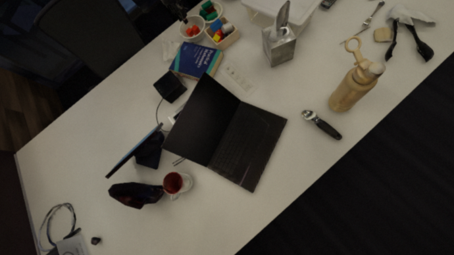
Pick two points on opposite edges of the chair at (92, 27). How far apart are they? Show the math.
Real size ≈ 43.5 cm
Edges: (66, 49), (121, 4)
Size in pixels = √((121 − 66)² + (49 − 4)²) = 71 px
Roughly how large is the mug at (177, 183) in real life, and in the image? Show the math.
Real size ≈ 9.7 cm
Edges: (168, 173), (183, 191)
Size in pixels = √((183 − 168)² + (191 − 173)²) = 23 px
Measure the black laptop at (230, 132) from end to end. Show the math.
Real size ≈ 40.4 cm
Edges: (182, 109), (271, 153)
Size in pixels = √((271 − 182)² + (153 − 109)²) = 99 px
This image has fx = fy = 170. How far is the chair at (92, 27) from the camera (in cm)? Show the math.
Depth = focal length × real size / size in pixels = 170 × 43.5 / 71 = 104.2 cm
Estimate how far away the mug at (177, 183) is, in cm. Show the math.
Depth = focal length × real size / size in pixels = 170 × 9.7 / 23 = 71.7 cm
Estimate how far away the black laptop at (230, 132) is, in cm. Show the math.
Depth = focal length × real size / size in pixels = 170 × 40.4 / 99 = 69.4 cm
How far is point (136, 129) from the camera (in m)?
0.921
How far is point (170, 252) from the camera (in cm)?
72.2
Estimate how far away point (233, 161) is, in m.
0.747
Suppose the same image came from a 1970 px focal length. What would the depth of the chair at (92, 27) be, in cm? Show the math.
Depth = focal length × real size / size in pixels = 1970 × 43.5 / 71 = 1207.0 cm
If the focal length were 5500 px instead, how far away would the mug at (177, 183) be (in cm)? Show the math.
Depth = focal length × real size / size in pixels = 5500 × 9.7 / 23 = 2319.6 cm
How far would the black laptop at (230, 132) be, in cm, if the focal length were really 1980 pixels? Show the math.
Depth = focal length × real size / size in pixels = 1980 × 40.4 / 99 = 808.0 cm
